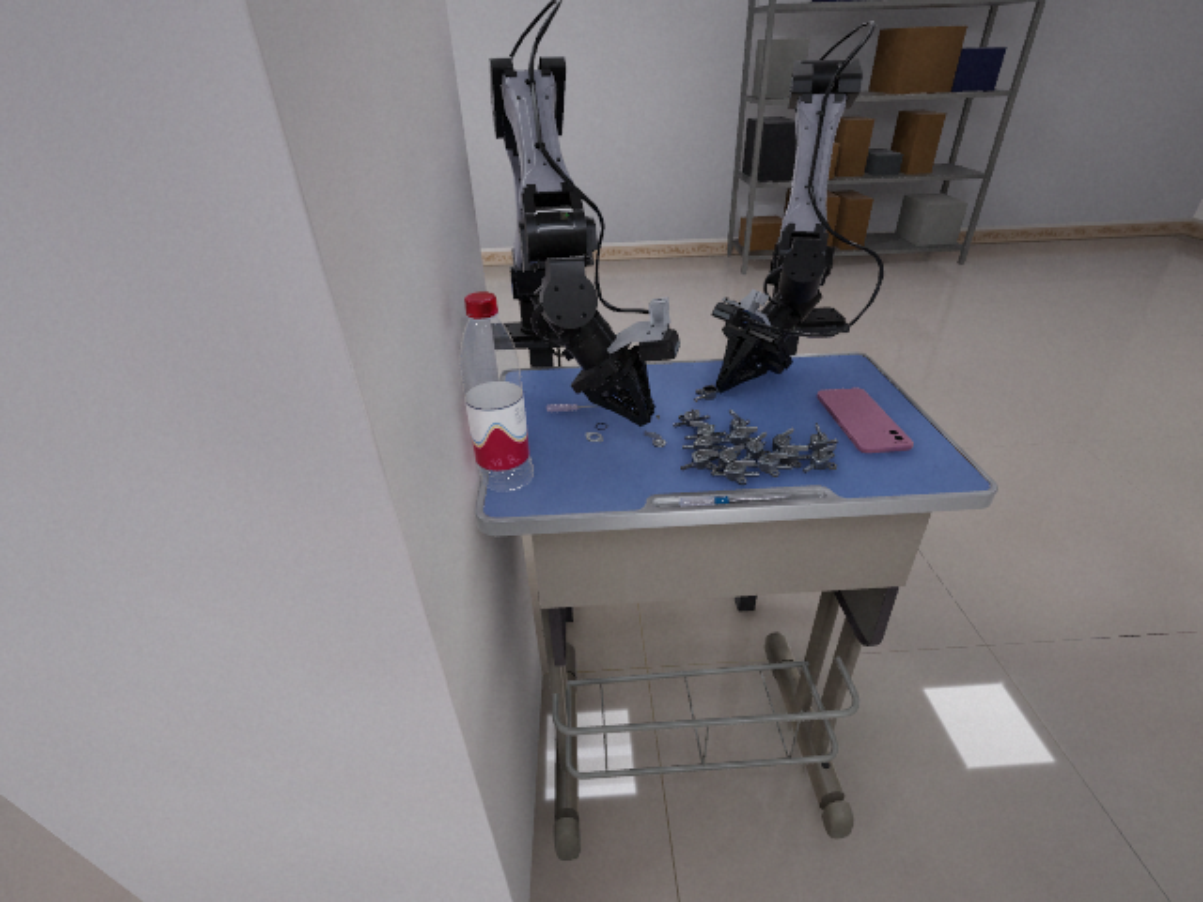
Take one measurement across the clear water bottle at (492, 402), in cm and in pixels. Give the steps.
Physical size ≈ 6.2 cm
Edges: (466, 406), (524, 399)
Size in pixels = √((524 - 466)² + (406 - 399)²) = 58 px
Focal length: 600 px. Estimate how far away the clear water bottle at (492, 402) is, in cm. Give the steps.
Distance from the camera = focal length × physical size / size in pixels = 600 × 6.2 / 58 = 64.1 cm
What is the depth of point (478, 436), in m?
0.662
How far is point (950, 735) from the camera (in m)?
1.239
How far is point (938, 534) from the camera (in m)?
1.742
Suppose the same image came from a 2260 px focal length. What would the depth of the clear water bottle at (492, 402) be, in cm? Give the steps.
Distance from the camera = focal length × physical size / size in pixels = 2260 × 6.2 / 58 = 241.6 cm
